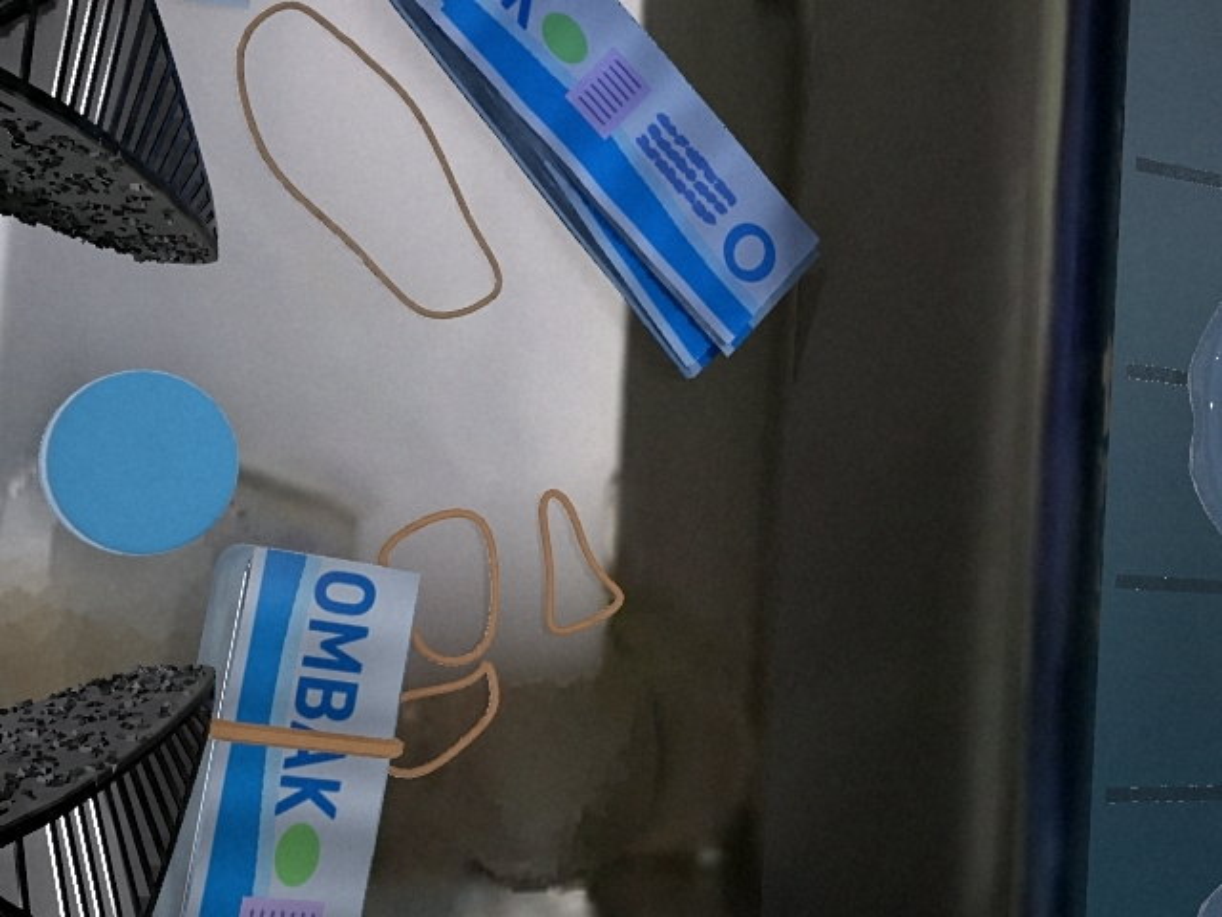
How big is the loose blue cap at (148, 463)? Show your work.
Real size ~ 3.3 cm
Endpoints: (38, 463), (238, 463)
Apparent size = 238 - 38 = 200 px
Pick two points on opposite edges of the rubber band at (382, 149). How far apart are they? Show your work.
Real size ~ 3.1 cm
Endpoints: (315, 217), (421, 111)
Apparent size = sqrt((421 - 315)**2 + (217 - 111)**2) = 150 px
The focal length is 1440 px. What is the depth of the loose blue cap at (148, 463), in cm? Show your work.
Depth = focal length * real size / apparent size = 1440 * 3.3 / 200 = 23.8 cm
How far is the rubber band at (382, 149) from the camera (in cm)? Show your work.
Depth = focal length * real size / apparent size = 1440 * 3.1 / 150 = 29.8 cm
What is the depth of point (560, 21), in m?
0.284
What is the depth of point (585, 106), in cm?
28.5
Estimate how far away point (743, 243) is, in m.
0.299
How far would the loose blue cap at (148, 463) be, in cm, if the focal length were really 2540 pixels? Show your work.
Depth = focal length * real size / apparent size = 2540 * 3.3 / 200 = 41.9 cm
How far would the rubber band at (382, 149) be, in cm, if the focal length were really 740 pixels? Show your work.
Depth = focal length * real size / apparent size = 740 * 3.1 / 150 = 15.3 cm
